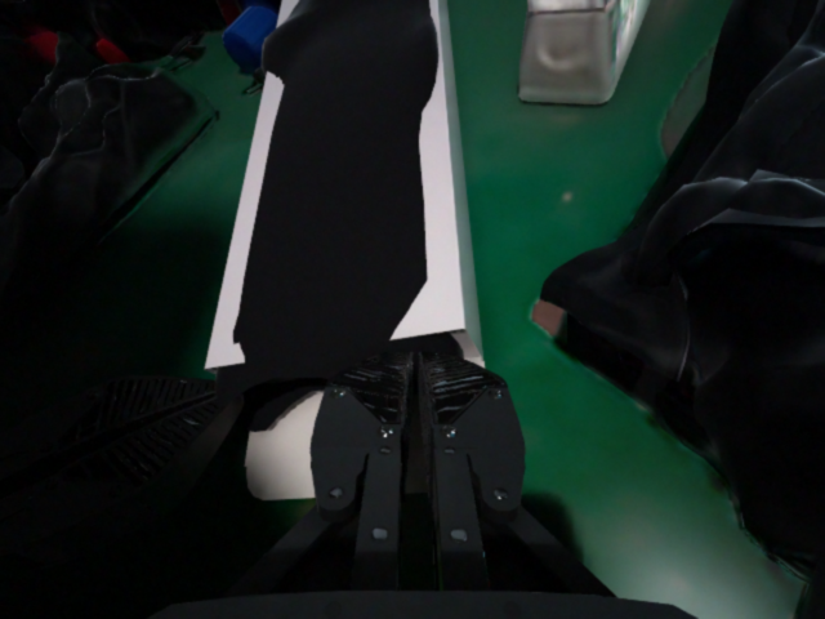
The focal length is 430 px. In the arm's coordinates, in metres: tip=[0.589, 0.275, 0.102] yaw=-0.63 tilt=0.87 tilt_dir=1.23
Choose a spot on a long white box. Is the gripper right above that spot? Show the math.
Long white box: pixel (446, 228)
Spot straight below the gripper: (426, 367)
Gap right in the picture ≈ 0.021 m
Gap up in the picture ≈ 0.050 m
Picture right, in the arm's axes = (cos(yaw), sin(yaw)) = (cos(-0.63), sin(-0.63)) = (0.808, -0.589)
Picture up, in the arm's axes = (-sin(yaw), cos(yaw)) = (0.589, 0.808)
Move = gap right × picture right + gap up × picture up = 0.021 × (0.808, -0.589) + 0.050 × (0.589, 0.808) = (0.046, 0.028) m
New position = tip + move = (0.589, 0.275) + (0.046, 0.028) = (0.635, 0.303) m
Length of the move = √(0.046² + 0.028²) = 0.054 m
Lined up (within 0.02 m)? 0.054 ≥ 0.02, so no
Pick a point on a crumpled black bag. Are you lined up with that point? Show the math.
Crumpled black bag: pixel (101, 105)
Spot straight below the gripper: (426, 367)
Gap right in the picture ≈ -0.249 m
Gap up in the picture ≈ 0.229 m
Picture right, in the arm's axes = (cos(yaw), sin(yaw)) = (cos(-0.63), sin(-0.63)) = (0.808, -0.589)
Picture up, in the arm's axes = (-sin(yaw), cos(yaw)) = (0.589, 0.808)
Move = gap right × picture right + gap up × picture up = -0.249 × (0.808, -0.589) + 0.229 × (0.589, 0.808) = (-0.066, 0.332) m
New position = tip + move = (0.589, 0.275) + (-0.066, 0.332) = (0.523, 0.607) m
Length of the move = √((-0.066)² + 0.332²) = 0.338 m
Lined up (within 0.02 m)? 0.338 ≥ 0.02, so no
